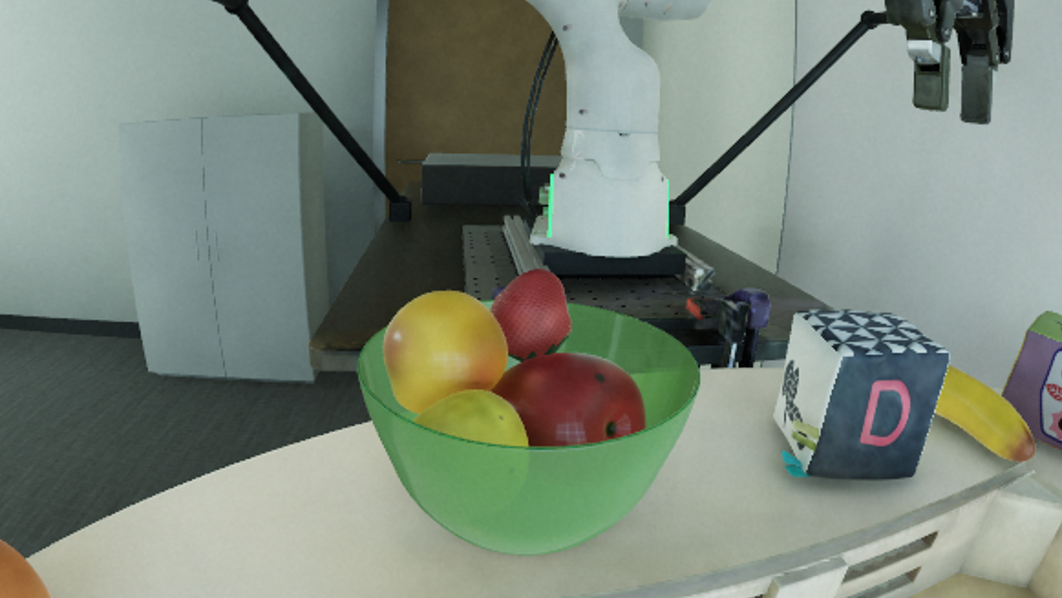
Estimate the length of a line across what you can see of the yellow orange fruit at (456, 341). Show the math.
True span: about 5.6 cm
Endpoints: (385, 365), (500, 328)
Apparent span = sqrt((500 - 385)^2 + (365 - 328)^2) = 121 px
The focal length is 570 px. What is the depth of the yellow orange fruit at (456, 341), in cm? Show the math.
Distance = focal length * true span / apparent span = 570 * 5.6 / 121 = 26.4 cm
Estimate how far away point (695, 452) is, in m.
0.321
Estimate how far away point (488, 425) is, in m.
0.213
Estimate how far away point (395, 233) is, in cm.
95.9
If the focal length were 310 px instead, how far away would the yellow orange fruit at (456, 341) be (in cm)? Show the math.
Distance = focal length * true span / apparent span = 310 * 5.6 / 121 = 14.3 cm
